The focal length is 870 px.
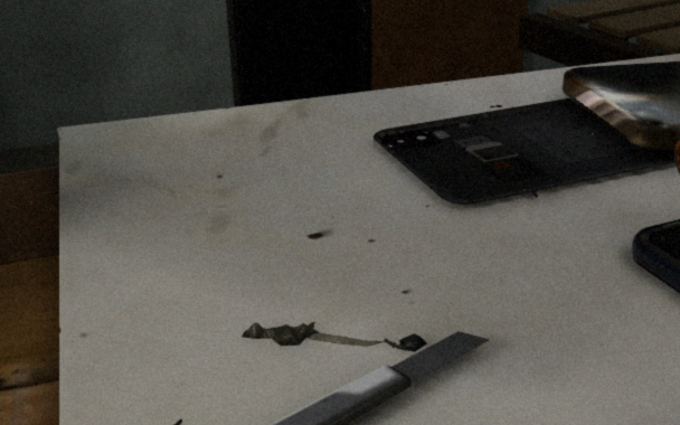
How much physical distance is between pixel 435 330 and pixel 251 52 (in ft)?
2.121

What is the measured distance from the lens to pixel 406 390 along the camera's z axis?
21.5 cm

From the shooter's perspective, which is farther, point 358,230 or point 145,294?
point 358,230

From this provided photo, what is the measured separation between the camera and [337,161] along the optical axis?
1.116ft

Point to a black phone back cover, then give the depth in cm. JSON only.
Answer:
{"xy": [540, 135], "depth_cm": 35.6}

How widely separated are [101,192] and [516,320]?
162 mm

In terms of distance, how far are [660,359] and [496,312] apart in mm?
44

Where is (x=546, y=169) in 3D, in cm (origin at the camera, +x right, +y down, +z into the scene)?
(7.7, -1.6, 32.7)

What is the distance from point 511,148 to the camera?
0.346 m

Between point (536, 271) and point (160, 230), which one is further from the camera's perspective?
point (160, 230)

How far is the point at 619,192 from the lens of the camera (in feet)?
1.019

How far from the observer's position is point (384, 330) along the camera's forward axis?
0.780ft

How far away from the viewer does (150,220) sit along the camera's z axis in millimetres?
298

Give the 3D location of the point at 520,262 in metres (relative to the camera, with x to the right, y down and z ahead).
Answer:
(0.056, 0.015, 0.269)

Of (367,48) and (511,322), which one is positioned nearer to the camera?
(511,322)

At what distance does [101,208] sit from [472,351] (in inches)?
5.83

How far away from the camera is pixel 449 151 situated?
0.344 meters

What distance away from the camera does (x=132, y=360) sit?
0.228 meters
